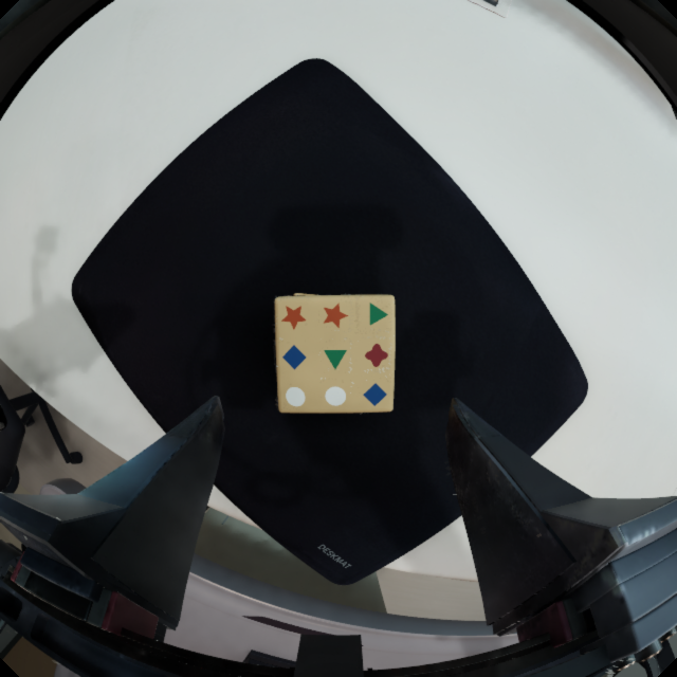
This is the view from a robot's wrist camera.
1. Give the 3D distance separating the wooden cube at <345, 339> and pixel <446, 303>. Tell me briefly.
That's roughly 9.2 cm.
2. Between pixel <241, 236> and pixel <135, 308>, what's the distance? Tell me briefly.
~9.8 cm
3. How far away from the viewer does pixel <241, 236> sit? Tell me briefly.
Somewhere near 20.1 cm.
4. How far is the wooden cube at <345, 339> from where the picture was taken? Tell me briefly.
I'd say 15.0 cm.
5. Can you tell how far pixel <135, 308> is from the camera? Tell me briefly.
Looks like 20.5 cm.
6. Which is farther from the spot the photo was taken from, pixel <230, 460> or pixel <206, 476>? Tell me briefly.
Pixel <230, 460> is more distant.
